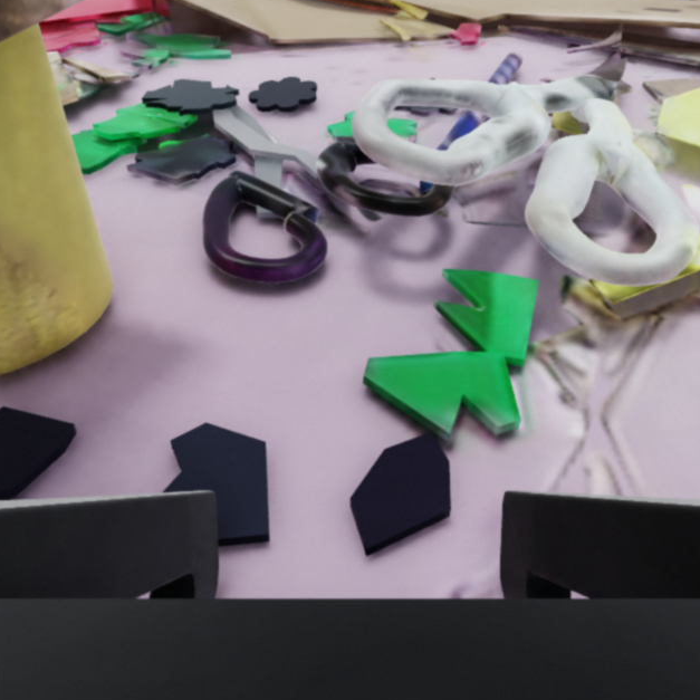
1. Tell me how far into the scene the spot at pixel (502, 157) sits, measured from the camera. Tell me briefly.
Looks like 6.4 inches.
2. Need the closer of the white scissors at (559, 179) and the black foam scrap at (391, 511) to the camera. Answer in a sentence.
The black foam scrap is in front.
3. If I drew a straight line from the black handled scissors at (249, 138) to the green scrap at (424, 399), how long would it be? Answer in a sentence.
That's roughly 5.4 inches.
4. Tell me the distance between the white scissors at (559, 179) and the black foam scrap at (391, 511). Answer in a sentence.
I'd say 3.8 inches.
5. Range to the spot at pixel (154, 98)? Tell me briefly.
9.9 inches.
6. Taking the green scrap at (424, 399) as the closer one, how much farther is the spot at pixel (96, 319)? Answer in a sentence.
My estimate is 0.9 inches.
